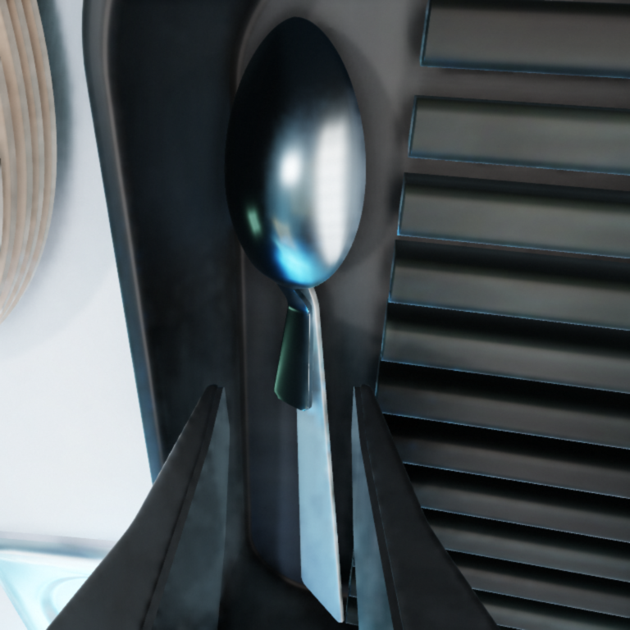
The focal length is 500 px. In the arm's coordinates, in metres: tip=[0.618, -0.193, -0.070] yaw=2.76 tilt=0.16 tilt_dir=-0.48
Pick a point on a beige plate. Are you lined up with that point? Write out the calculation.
Beige plate: pixel (23, 134)
Where the gripper would land: (314, 327)
Gap right in the image ≈ -0.059 m
Gap up in the image ≈ 0.040 m
Image right, in the arm's axes = (cos(yaw), sin(yaw)) = (cos(2.76), sin(2.76)) = (-0.928, 0.372)
Image up, in the arm's axes = (-sin(yaw), cos(yaw)) = (-0.372, -0.928)
Move = gap right × image right + gap up × image up = -0.059 × (-0.928, 0.372) + 0.040 × (-0.372, -0.928) = (0.040, -0.059) m
New position = tip + move = (0.618, -0.193) + (0.040, -0.059) = (0.658, -0.252) m
Length of the move = √(0.040² + (-0.059)²) = 0.071 m
Lined up (within 0.02 m)? 0.071 ≥ 0.02, so no
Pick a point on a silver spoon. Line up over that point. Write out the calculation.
Silver spoon: pixel (280, 95)
Where the gripper would land: (314, 327)
Gap right in the image ≈ -0.005 m
Gap up in the image ≈ 0.048 m
Image right, in the arm's axes = (cos(yaw), sin(yaw)) = (cos(2.76), sin(2.76)) = (-0.928, 0.372)
Image up, in the arm's axes = (-sin(yaw), cos(yaw)) = (-0.372, -0.928)
Move = gap right × image right + gap up × image up = -0.005 × (-0.928, 0.372) + 0.048 × (-0.372, -0.928) = (-0.013, -0.046) m
New position = tip + move = (0.618, -0.193) + (-0.013, -0.046) = (0.605, -0.239) m
Length of the move = √((-0.013)² + (-0.046)²) = 0.048 m
Lined up already (within 0.02 m)? 0.048 ≥ 0.02, so no
